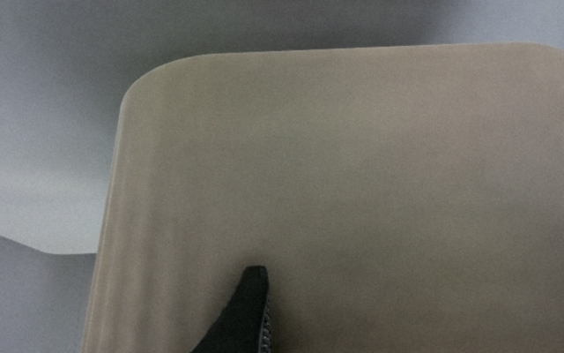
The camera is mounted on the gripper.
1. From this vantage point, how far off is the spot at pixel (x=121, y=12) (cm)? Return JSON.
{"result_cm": 23.9}
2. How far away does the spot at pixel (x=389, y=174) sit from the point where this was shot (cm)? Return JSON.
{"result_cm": 13.8}
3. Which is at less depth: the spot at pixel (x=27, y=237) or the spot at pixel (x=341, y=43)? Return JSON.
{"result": "spot at pixel (x=341, y=43)"}
